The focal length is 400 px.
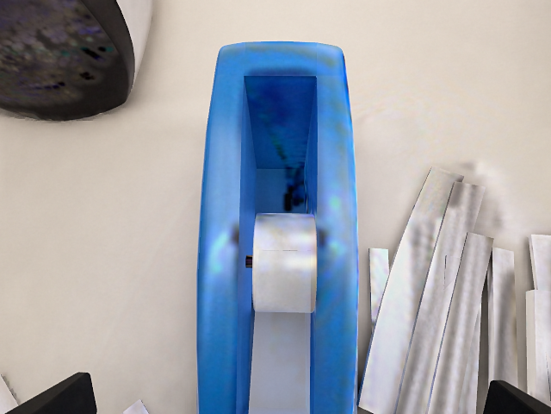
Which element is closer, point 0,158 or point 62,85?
point 62,85

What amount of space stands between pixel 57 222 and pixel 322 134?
0.592 feet

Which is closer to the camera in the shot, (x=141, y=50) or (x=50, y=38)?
(x=50, y=38)

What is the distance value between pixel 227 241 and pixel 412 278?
0.400 ft

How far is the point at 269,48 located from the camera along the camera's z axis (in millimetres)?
164

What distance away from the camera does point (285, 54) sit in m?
0.16

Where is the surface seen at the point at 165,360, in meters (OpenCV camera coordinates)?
(-0.059, 0.083, 0.218)

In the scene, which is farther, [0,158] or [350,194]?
[0,158]

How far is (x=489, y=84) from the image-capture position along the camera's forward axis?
27.6 centimetres

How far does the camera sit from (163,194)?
25.1cm

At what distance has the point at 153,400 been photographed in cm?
21.1

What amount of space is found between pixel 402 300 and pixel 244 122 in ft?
0.42

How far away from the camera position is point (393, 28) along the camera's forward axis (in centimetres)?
29.3

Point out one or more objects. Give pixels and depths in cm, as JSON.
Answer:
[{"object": "blue tape dispenser", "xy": [273, 312], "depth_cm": 13.1}]

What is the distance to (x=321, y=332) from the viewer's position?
14.9cm

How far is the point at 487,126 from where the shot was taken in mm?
265

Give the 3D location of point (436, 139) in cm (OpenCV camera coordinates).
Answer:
(10.5, -4.4, 26.2)

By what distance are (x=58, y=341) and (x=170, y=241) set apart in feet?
0.26
